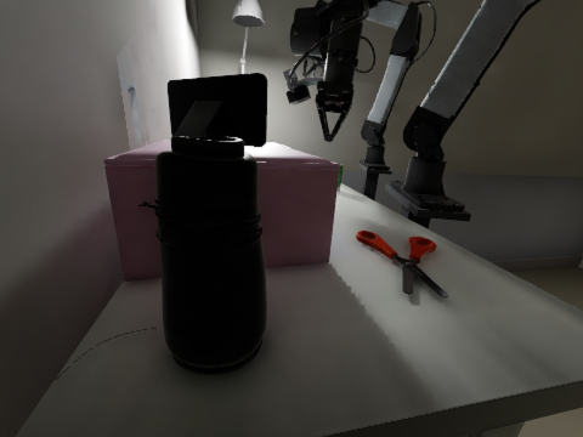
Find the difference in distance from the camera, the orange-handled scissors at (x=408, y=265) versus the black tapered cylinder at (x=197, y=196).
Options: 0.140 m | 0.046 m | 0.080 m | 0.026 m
0.140 m
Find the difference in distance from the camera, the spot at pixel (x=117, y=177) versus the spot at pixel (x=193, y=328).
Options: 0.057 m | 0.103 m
0.057 m
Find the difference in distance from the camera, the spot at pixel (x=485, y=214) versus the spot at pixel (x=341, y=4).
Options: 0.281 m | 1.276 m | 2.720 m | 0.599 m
1.276 m
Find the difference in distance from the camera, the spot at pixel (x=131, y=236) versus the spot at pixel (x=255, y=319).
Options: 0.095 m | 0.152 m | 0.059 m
0.059 m
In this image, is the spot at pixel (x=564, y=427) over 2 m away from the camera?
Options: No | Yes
No
